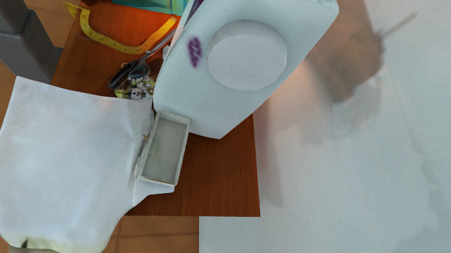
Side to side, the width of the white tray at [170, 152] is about 6.0 centimetres.
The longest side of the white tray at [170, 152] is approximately 11.9 centimetres.
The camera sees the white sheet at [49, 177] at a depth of 26.4 centimetres.
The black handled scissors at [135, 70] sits 38.1 centimetres from the camera.
